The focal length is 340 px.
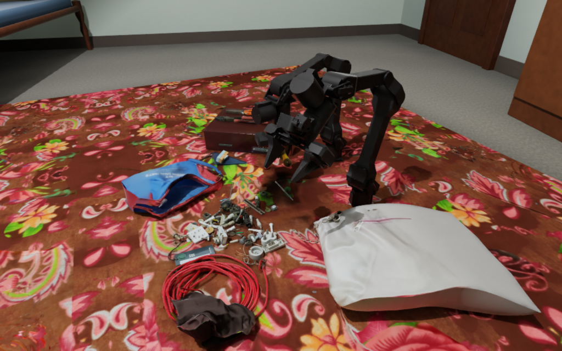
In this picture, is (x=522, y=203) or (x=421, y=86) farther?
(x=421, y=86)

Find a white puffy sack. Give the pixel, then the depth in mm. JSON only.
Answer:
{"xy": [359, 248], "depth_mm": 824}

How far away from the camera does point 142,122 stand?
175.8cm

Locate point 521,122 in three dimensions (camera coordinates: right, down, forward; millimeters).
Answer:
(1203, -268, 1706)

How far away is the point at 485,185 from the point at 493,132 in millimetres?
522

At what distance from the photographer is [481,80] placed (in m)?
2.306

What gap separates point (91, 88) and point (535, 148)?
254.1cm

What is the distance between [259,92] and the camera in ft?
7.009

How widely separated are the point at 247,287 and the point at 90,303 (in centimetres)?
37.6

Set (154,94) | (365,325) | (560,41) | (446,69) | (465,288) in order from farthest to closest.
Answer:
(446,69), (154,94), (560,41), (365,325), (465,288)

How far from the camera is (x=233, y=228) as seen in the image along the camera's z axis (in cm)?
103.1

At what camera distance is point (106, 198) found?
1.186m

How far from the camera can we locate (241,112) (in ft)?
5.161

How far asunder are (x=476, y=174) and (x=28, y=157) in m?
1.815

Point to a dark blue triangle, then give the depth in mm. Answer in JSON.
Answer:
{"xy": [232, 160], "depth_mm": 1386}

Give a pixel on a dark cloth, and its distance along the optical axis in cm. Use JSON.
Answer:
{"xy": [223, 326], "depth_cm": 70.4}

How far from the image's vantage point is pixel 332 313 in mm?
784

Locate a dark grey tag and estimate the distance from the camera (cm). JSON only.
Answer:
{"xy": [198, 253], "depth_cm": 94.9}

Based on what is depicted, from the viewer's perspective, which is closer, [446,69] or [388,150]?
[388,150]

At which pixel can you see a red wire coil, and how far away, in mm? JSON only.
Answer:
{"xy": [217, 266], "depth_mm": 891}

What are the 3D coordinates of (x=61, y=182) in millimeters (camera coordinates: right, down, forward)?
(-822, 28, 1274)

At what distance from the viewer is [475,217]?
3.509 feet
